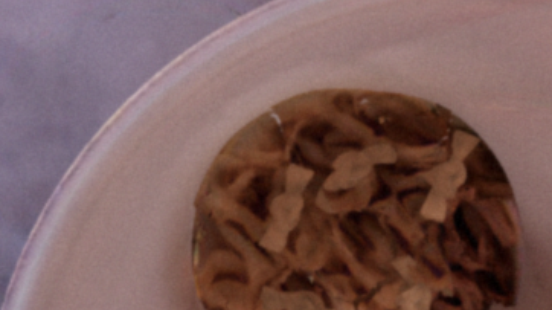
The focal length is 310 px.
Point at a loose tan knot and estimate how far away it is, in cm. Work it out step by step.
Pixel: (446, 171)
Opposite edges: (424, 216), (468, 134)
Span in pixels = sqrt((468 - 424)^2 + (216 - 134)^2) = 93 px
True span: about 6.7 cm
Distance from the camera = focal length * true span / span in pixels = 310 * 6.7 / 93 = 22.3 cm
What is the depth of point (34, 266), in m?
0.090
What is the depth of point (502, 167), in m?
0.237
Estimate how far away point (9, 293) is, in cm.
9.0
